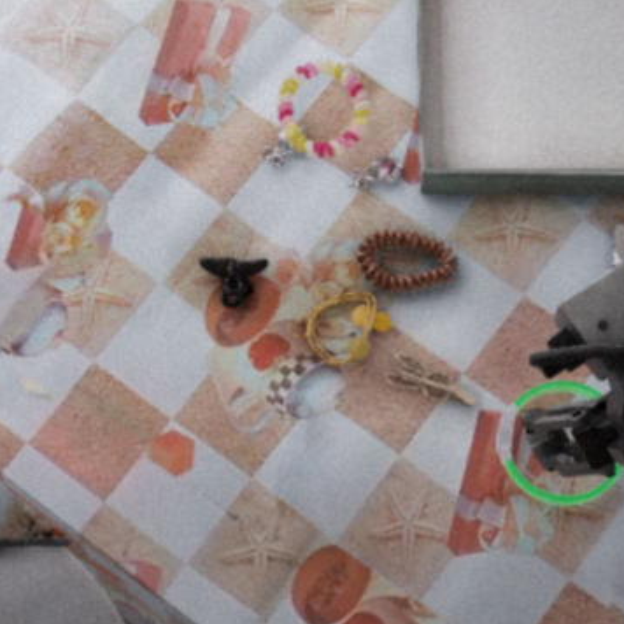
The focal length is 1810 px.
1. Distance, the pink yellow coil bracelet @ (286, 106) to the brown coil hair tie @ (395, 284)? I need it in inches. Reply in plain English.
The Euclidean distance from the pink yellow coil bracelet @ (286, 106) to the brown coil hair tie @ (395, 284) measures 6 in.
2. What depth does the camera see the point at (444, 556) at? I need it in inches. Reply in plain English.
From where the picture was taken, the point at (444, 556) is about 44 in away.
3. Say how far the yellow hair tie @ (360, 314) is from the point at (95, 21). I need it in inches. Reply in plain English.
The actual distance between the yellow hair tie @ (360, 314) and the point at (95, 21) is close to 11 in.
